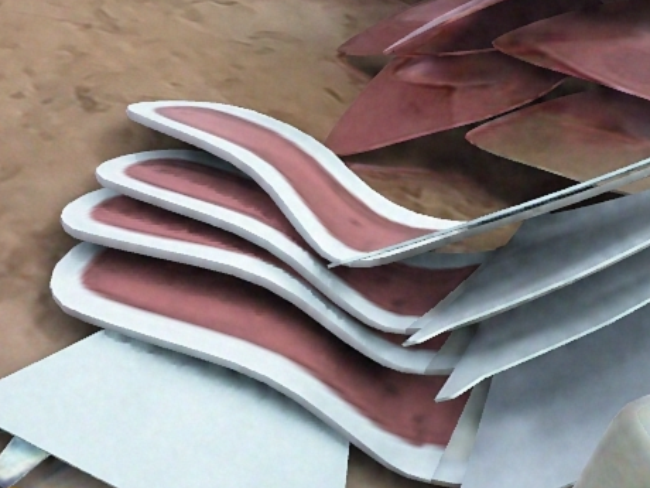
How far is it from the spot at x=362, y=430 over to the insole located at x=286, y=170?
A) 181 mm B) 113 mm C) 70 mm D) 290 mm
B
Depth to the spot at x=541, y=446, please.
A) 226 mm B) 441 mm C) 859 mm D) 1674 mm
A
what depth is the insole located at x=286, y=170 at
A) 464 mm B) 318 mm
B
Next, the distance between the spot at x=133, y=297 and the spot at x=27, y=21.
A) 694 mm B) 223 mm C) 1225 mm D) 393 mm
B
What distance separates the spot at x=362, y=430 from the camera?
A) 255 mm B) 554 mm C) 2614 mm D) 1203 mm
A
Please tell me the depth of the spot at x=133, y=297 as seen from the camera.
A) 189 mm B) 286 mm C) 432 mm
B
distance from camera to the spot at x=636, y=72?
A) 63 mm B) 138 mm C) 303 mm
C
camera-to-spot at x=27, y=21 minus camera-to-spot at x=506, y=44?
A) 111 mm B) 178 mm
A
